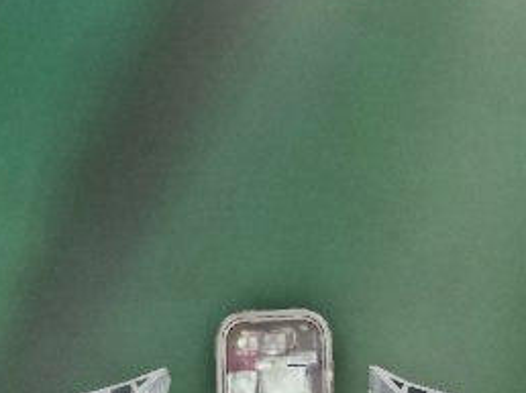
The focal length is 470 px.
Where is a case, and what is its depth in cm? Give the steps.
Location: (257, 375)
Opposite edges: (216, 379), (333, 379)
Size in pixels = 333 - 216 = 117 px
True size: about 3.6 cm
Distance = focal length * true size / size in pixels = 470 * 3.6 / 117 = 14.5 cm
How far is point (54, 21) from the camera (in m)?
0.19
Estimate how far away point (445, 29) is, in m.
0.17
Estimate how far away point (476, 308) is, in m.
0.15
